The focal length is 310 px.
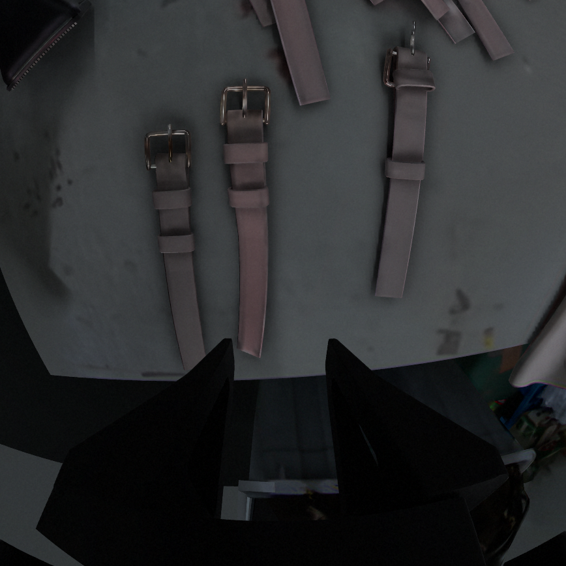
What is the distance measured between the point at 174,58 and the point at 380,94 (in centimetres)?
11.7

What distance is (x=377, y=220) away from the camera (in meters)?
0.18

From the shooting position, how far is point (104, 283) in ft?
0.64

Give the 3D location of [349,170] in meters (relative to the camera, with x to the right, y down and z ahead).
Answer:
(0.038, -0.065, 0.167)

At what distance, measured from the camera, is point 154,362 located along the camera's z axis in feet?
0.76

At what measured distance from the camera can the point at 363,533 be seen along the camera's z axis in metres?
0.03

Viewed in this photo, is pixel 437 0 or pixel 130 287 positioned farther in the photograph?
pixel 130 287

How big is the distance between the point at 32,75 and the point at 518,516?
51.80 inches

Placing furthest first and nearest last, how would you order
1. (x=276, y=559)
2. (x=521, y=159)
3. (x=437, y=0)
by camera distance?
(x=521, y=159), (x=437, y=0), (x=276, y=559)

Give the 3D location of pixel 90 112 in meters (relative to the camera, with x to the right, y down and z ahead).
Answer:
(-0.116, -0.104, 0.142)

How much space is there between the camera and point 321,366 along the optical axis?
9.22 inches

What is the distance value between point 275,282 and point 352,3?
0.591 feet

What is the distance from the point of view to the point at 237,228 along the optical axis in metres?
0.18

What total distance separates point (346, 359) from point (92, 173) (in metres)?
0.18

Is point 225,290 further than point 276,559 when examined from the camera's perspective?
Yes

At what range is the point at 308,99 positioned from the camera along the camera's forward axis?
0.467ft

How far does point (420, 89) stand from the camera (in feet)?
0.44
